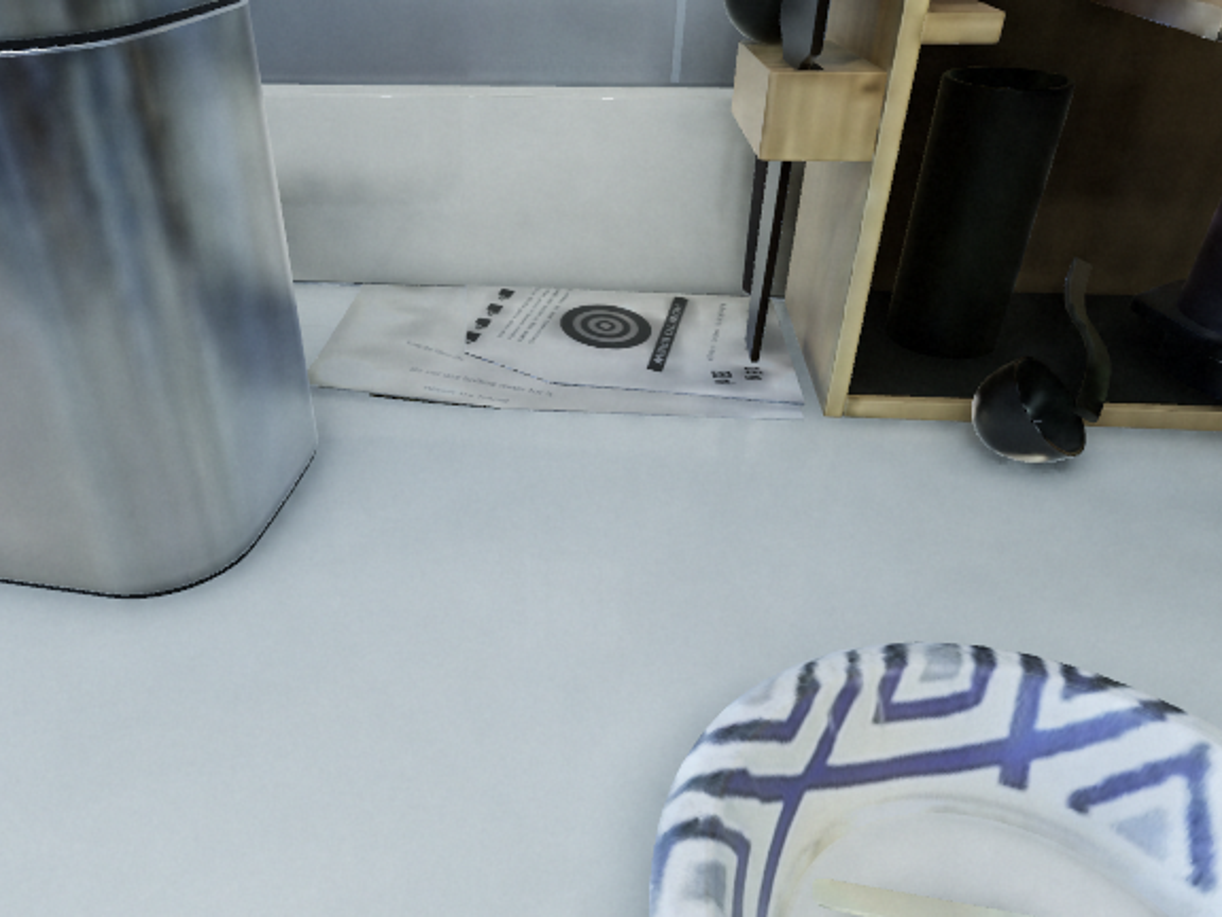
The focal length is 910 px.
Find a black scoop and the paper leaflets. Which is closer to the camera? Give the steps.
Black scoop: pixel (1017, 395), depth ≈ 33.1 cm
Paper leaflets: pixel (707, 340), depth ≈ 43.7 cm
Depths: 33.1 < 43.7
Closer to the camera: black scoop
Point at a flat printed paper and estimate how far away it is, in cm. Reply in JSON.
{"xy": [416, 336], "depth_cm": 44.9}
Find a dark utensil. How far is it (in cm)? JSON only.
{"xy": [777, 196], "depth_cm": 34.8}
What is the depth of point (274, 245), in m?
0.31
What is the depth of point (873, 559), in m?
0.30
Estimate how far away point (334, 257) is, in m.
0.50
